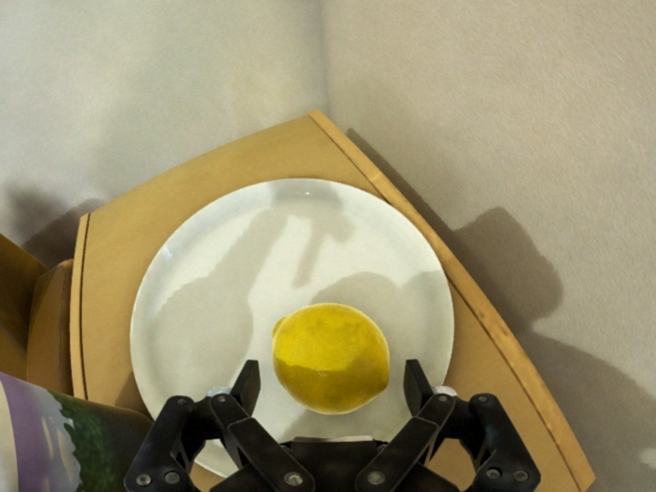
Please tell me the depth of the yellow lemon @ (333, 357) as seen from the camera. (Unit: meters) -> 0.133m
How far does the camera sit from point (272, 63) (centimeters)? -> 46.2cm
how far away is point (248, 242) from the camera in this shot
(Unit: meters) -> 0.257m
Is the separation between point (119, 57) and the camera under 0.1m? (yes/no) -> no
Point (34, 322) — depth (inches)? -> 10.5in
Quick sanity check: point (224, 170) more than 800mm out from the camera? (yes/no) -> no
